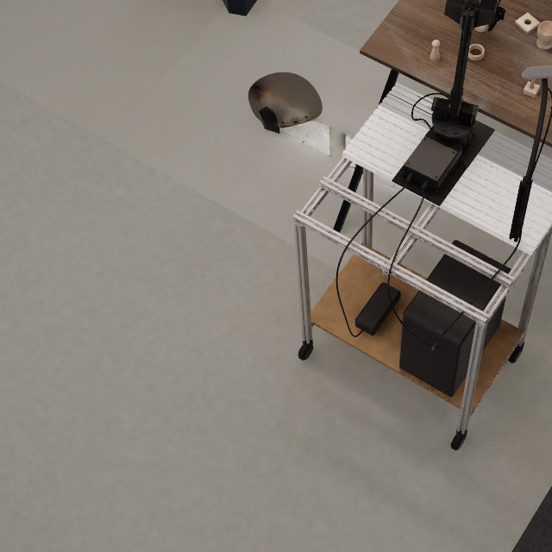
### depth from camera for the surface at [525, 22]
Close to 3.20 meters.

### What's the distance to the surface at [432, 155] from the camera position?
I'd say 2.97 meters.

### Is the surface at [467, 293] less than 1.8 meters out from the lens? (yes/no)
no

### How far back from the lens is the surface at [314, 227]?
I'd say 2.95 meters.

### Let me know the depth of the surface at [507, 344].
Estimated at 3.38 meters.

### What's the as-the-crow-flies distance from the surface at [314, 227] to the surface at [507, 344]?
Somewhere around 0.73 meters.

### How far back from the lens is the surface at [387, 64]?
Roughly 3.16 meters.

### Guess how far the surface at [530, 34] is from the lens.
About 3.18 meters.

